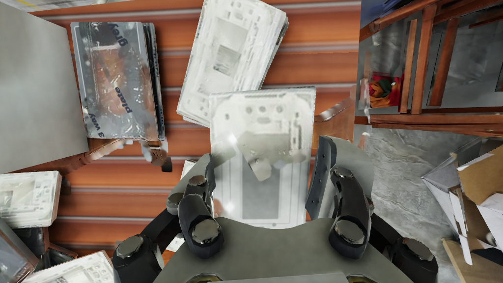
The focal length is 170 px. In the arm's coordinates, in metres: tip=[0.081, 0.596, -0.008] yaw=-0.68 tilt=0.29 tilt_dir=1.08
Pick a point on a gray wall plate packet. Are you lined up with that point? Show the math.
Gray wall plate packet: pixel (121, 54)
Going straight down, the gripper lands at: (261, 147)
Offset right in the image: about -0.151 m
Offset up in the image: about 0.101 m
Image right, in the arm's axes = (cos(yaw), sin(yaw)) = (cos(-0.68), sin(-0.68)) = (0.778, -0.629)
Image up, in the arm's axes = (-sin(yaw), cos(yaw)) = (0.629, 0.778)
Move = offset right * image right + offset up * image up = -0.151 * (0.778, -0.629) + 0.101 * (0.629, 0.778) = (-0.054, 0.174) m
Goal = tip + move = (0.081, 0.596) + (-0.054, 0.174) = (0.027, 0.770) m
Distance to move = sqrt((-0.054)^2 + 0.174^2) = 0.182 m
Lined up (within 0.02 m)? 0.182 >= 0.02, so no
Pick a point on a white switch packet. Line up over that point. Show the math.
White switch packet: pixel (35, 193)
Going straight down, the gripper lands at: (261, 147)
Offset right in the image: about -0.283 m
Offset up in the image: about -0.062 m
Image right, in the arm's axes = (cos(yaw), sin(yaw)) = (cos(-0.68), sin(-0.68)) = (0.778, -0.629)
Image up, in the arm's axes = (-sin(yaw), cos(yaw)) = (0.629, 0.778)
Move = offset right * image right + offset up * image up = -0.283 * (0.778, -0.629) + (-0.062) * (0.629, 0.778) = (-0.259, 0.130) m
Goal = tip + move = (0.081, 0.596) + (-0.259, 0.130) = (-0.178, 0.726) m
Distance to move = sqrt((-0.259)^2 + 0.130^2) = 0.290 m
Lined up to begin with (within 0.02 m)? 0.290 >= 0.02, so no
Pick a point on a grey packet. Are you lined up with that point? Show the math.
Grey packet: pixel (151, 27)
Going straight down, the gripper lands at: (261, 147)
Offset right in the image: about -0.123 m
Offset up in the image: about 0.132 m
Image right, in the arm's axes = (cos(yaw), sin(yaw)) = (cos(-0.68), sin(-0.68)) = (0.778, -0.629)
Image up, in the arm's axes = (-sin(yaw), cos(yaw)) = (0.629, 0.778)
Move = offset right * image right + offset up * image up = -0.123 * (0.778, -0.629) + 0.132 * (0.629, 0.778) = (-0.013, 0.180) m
Goal = tip + move = (0.081, 0.596) + (-0.013, 0.180) = (0.068, 0.776) m
Distance to move = sqrt((-0.013)^2 + 0.180^2) = 0.180 m
Lined up (within 0.02 m)? 0.180 >= 0.02, so no
